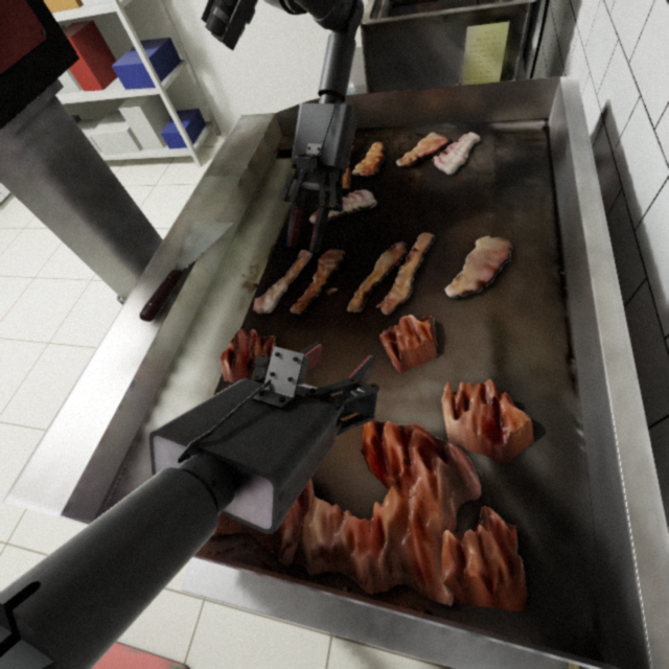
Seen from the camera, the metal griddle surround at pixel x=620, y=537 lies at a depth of 34.4 cm.
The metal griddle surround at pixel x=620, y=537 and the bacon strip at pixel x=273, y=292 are 53.6 cm apart.
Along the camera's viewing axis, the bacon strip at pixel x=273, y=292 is 64.5 cm out.
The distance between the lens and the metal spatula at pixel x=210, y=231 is 69.7 cm.
